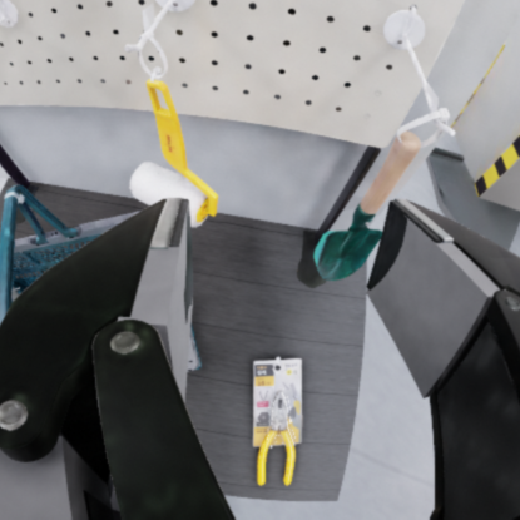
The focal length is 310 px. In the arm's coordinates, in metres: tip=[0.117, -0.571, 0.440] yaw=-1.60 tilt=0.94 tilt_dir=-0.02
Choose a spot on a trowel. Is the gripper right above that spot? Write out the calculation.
Trowel: pixel (333, 247)
Spot straight below the gripper: (227, 352)
Offset right in the image: about 0.098 m
Offset up in the image: about 0.083 m
Image right, in the arm's axes = (cos(yaw), sin(yaw)) = (cos(-1.60), sin(-1.60)) = (-0.029, -1.000)
Image up, in the arm's axes = (-sin(yaw), cos(yaw)) = (1.000, -0.029)
Move = offset right * image right + offset up * image up = 0.098 * (-0.029, -1.000) + 0.083 * (1.000, -0.029) = (0.080, -0.100) m
Target = tip + move = (0.117, -0.571) + (0.080, -0.100) = (0.197, -0.671) m
Distance to move = sqrt(0.080^2 + (-0.100)^2) = 0.128 m
Lined up (within 0.02 m)? 0.128 >= 0.02, so no
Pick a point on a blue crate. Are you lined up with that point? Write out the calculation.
Blue crate: pixel (25, 246)
Spot straight below the gripper: (227, 352)
Offset right in the image: about -0.272 m
Offset up in the image: about 0.110 m
Image right, in the arm's axes = (cos(yaw), sin(yaw)) = (cos(-1.60), sin(-1.60)) = (-0.029, -1.000)
Image up, in the arm's axes = (-sin(yaw), cos(yaw)) = (1.000, -0.029)
Move = offset right * image right + offset up * image up = -0.272 * (-0.029, -1.000) + 0.110 * (1.000, -0.029) = (0.118, 0.269) m
Target = tip + move = (0.117, -0.571) + (0.118, 0.269) = (0.235, -0.302) m
Distance to move = sqrt(0.118^2 + 0.269^2) = 0.294 m
Lined up (within 0.02 m)? 0.294 >= 0.02, so no
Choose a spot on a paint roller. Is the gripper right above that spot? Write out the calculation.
Paint roller: pixel (143, 186)
Spot straight below the gripper: (227, 352)
Offset right in the image: about -0.088 m
Offset up in the image: about 0.137 m
Image right, in the arm's axes = (cos(yaw), sin(yaw)) = (cos(-1.60), sin(-1.60)) = (-0.029, -1.000)
Image up, in the arm's axes = (-sin(yaw), cos(yaw)) = (1.000, -0.029)
Move = offset right * image right + offset up * image up = -0.088 * (-0.029, -1.000) + 0.137 * (1.000, -0.029) = (0.140, 0.084) m
Target = tip + move = (0.117, -0.571) + (0.140, 0.084) = (0.257, -0.487) m
Distance to move = sqrt(0.140^2 + 0.084^2) = 0.163 m
Lined up (within 0.02 m)? 0.163 >= 0.02, so no
